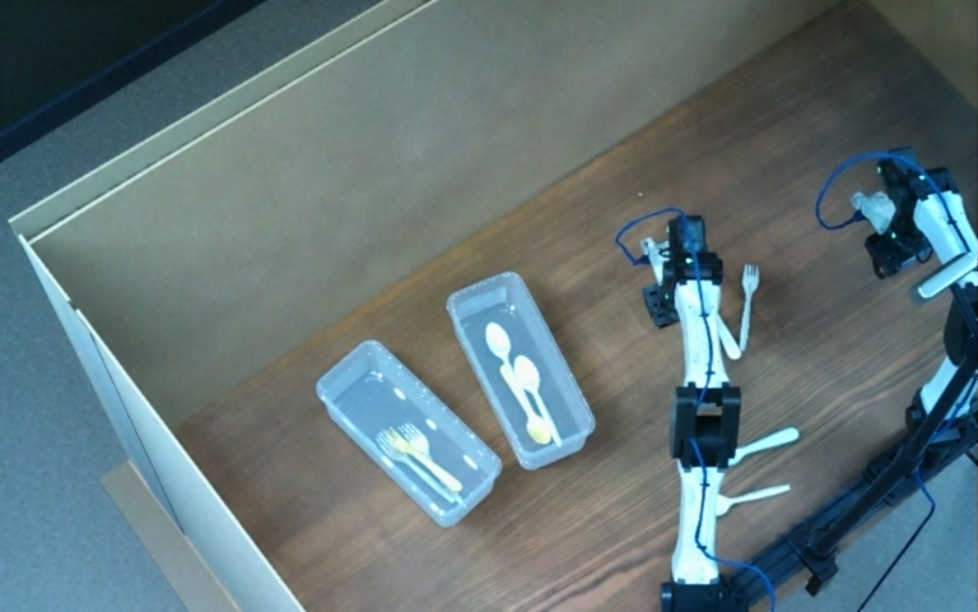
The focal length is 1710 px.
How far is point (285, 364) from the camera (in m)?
2.882
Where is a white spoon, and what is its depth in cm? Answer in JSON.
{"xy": [496, 332], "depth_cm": 290.2}
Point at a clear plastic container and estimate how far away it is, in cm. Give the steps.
Pixel: (368, 393)
Opposite edges: (338, 363), (479, 502)
Size in the image = sqrt((479 - 338)**2 + (502 - 363)**2) = 198 px
True size ~ 32.3 cm
Depth = focal length * true size / size in the image = 1710 * 32.3 / 198 = 279.0 cm
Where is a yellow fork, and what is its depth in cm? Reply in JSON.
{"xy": [403, 448], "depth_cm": 280.6}
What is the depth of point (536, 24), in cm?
254.1
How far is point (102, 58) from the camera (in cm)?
387.3
